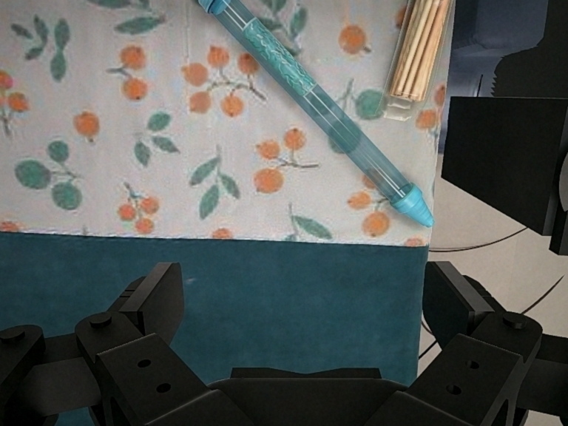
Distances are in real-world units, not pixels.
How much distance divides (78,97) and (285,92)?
0.205 metres

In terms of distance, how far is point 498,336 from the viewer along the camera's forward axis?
0.095 metres

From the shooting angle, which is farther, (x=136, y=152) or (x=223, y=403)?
(x=136, y=152)

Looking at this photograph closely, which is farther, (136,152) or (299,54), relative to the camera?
(136,152)

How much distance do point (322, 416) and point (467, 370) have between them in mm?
28

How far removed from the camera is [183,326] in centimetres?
48.1

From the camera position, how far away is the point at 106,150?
42.5 centimetres

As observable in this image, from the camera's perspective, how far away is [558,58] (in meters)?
0.906

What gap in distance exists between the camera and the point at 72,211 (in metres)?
0.444

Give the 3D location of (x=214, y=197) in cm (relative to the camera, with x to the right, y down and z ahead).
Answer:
(-7.3, -1.6, 43.7)

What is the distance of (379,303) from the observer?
46.7cm

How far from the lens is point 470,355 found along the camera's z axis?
0.263ft

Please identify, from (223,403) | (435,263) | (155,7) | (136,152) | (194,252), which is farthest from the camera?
(194,252)

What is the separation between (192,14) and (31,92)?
0.584 ft

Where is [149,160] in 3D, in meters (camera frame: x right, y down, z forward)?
(-0.138, -0.054, 0.427)

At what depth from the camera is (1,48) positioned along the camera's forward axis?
1.313ft

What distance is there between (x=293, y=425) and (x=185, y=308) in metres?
0.425

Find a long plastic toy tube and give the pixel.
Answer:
[335, 126]
